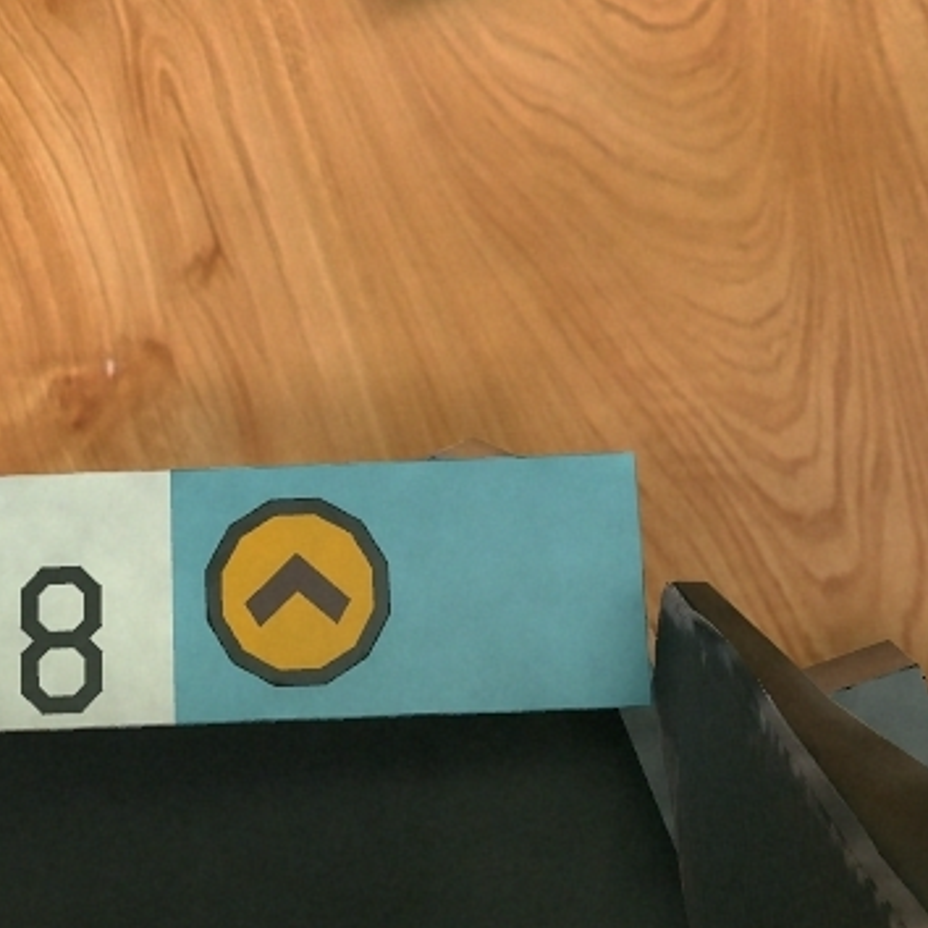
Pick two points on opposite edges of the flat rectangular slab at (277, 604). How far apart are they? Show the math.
Real span ≈ 2.6 cm
Edges: (272, 466), (282, 720)
Span in pixels = √((282 - 272)² + (720 - 466)²) = 254 px
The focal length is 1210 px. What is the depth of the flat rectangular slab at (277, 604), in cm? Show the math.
Distance from the camera = focal length × real span / span in pixels = 1210 × 2.6 / 254 = 12.4 cm
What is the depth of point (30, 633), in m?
0.125
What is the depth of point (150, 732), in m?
0.171
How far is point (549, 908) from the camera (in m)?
0.159
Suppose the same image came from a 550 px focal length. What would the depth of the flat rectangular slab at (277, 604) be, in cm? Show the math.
Distance from the camera = focal length × real span / span in pixels = 550 × 2.6 / 254 = 5.6 cm
